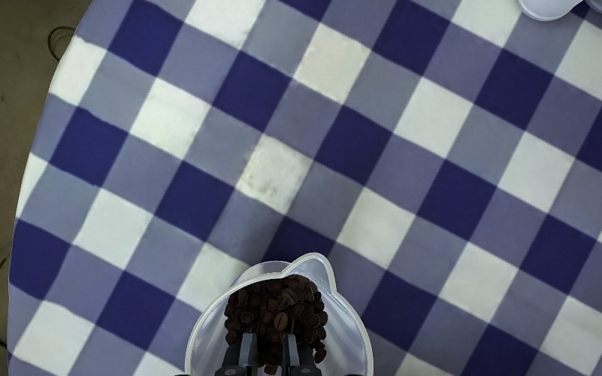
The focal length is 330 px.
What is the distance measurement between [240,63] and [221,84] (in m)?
0.020

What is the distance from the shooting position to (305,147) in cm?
23.2

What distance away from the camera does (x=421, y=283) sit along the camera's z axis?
23.6cm

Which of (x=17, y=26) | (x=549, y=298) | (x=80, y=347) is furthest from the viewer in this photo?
(x=17, y=26)

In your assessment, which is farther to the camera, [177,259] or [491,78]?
[491,78]

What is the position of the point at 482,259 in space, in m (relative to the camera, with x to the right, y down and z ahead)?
(0.126, 0.050, 0.241)

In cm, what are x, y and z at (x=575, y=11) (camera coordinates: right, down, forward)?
(19.0, -12.3, 25.4)

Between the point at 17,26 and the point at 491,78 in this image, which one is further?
the point at 17,26

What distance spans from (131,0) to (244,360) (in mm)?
242

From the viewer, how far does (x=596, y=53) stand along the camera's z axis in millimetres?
255

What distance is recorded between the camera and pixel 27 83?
0.913 meters

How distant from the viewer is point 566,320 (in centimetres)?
24.5

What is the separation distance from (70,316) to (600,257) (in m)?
0.375

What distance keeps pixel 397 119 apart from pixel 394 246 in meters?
0.089

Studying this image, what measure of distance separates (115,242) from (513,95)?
29.8 centimetres

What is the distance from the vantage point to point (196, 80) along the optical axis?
8.90 inches

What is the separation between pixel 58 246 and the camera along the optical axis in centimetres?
21.1

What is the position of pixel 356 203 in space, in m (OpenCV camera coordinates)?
(0.038, 0.011, 0.234)

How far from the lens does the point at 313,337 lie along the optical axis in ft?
0.629

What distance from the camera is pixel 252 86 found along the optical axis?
0.230 m

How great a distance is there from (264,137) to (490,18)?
179 mm

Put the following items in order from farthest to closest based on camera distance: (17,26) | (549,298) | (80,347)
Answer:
(17,26) → (549,298) → (80,347)

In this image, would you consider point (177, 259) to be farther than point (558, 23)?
No
